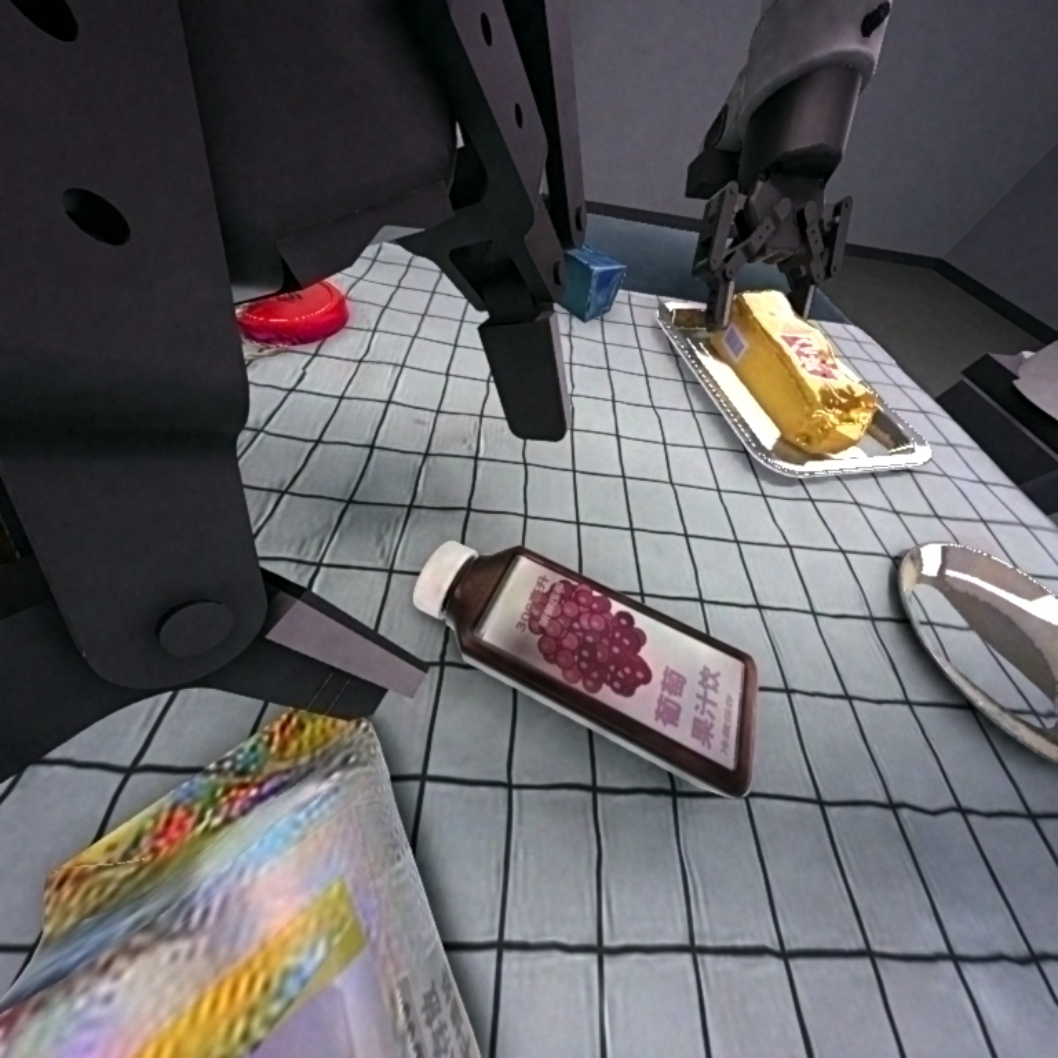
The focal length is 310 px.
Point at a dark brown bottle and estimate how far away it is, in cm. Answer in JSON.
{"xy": [639, 656], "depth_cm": 13.3}
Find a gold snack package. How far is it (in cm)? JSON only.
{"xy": [787, 353], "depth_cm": 27.2}
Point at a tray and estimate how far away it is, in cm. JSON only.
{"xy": [903, 449], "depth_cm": 27.6}
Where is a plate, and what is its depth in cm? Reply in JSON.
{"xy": [953, 569], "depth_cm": 22.1}
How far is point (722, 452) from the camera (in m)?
0.262
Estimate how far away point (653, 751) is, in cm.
11.9
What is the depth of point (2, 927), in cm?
10.1
